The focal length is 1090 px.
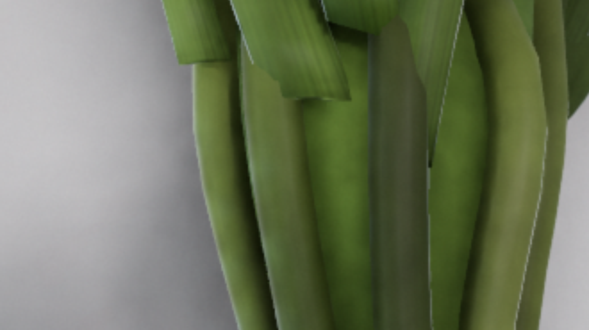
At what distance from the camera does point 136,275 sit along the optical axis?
0.13 m

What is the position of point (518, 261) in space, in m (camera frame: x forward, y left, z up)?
(0.092, -0.019, -0.008)

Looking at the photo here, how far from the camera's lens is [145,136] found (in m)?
0.14

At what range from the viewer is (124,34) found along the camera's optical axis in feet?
0.47

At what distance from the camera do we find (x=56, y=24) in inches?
5.67

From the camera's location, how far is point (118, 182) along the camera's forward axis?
136 millimetres

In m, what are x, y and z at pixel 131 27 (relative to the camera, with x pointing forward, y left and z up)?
(0.144, 0.021, 0.018)

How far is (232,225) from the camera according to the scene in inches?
3.89

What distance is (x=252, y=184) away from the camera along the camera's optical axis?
0.10 m

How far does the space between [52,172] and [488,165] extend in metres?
0.06

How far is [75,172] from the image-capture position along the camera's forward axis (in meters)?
0.14

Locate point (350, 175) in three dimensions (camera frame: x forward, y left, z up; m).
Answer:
(0.094, -0.005, -0.001)

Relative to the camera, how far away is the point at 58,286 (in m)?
0.13
